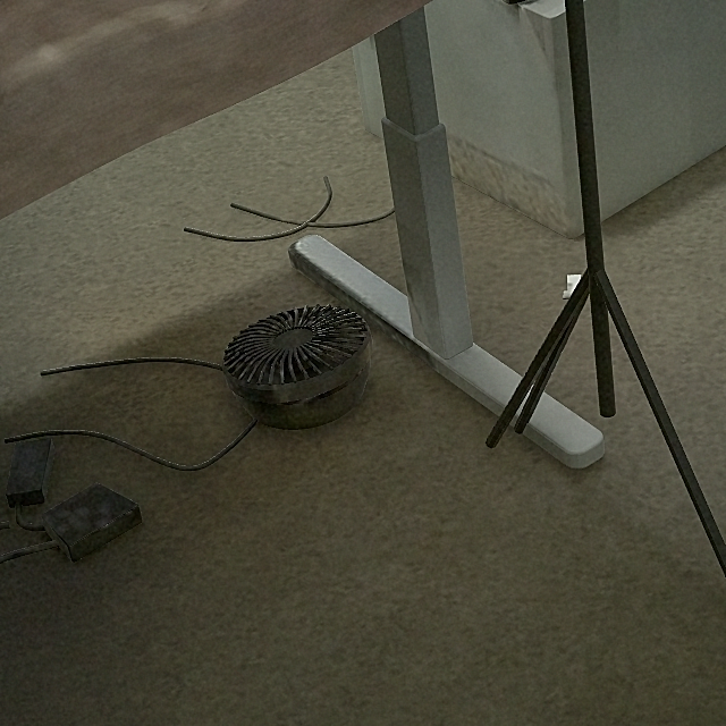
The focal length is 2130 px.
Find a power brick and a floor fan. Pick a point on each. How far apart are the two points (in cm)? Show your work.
Power brick: pixel (33, 463), depth: about 285.8 cm
Floor fan: pixel (288, 361), depth: about 283.8 cm
Offset across the image: about 36.9 cm
Depth offset = 285.8 - 283.8 = 2.0 cm
Distance = sqrt(offset across the image^2 + depth offset^2) = sqrt(36.9^2 + 2.0^2) = 37.0 cm
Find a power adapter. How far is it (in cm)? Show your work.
Position in the image: (99, 506)
Edges: (55, 539), (126, 498)
Size in the image = sqrt((126 - 55)^2 + (539 - 498)^2) = 82 px
True size: about 10.6 cm
Depth = focal length * true size / size in the image = 2130 * 10.6 / 82 = 275.3 cm
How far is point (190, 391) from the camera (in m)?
2.978
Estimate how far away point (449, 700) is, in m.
2.452
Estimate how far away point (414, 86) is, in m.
2.648
